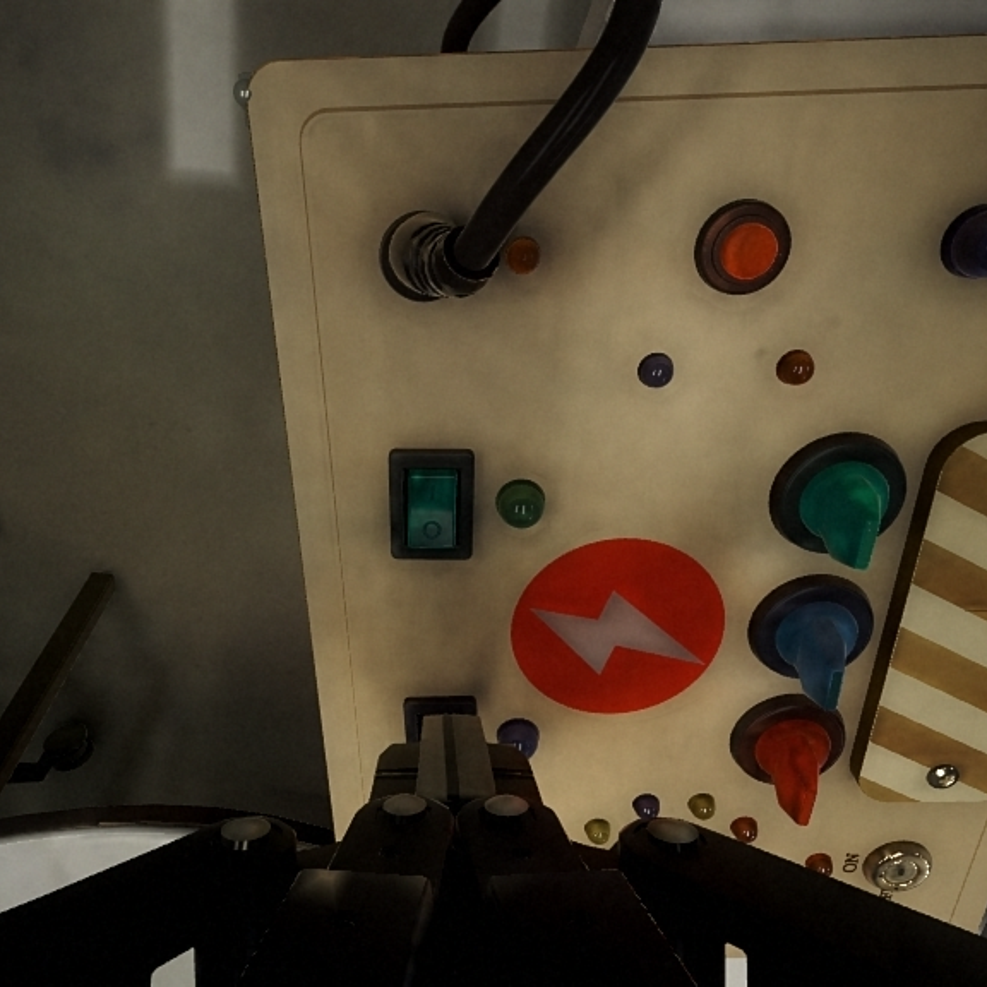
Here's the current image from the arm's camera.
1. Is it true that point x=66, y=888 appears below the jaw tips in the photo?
yes
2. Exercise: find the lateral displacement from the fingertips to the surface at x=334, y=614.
left 2.1 cm
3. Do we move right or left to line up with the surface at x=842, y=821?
right
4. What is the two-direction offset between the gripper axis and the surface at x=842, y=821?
right 8.6 cm / down 2.3 cm
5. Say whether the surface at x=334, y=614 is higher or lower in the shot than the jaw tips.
higher
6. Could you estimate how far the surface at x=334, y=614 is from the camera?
15.1 cm
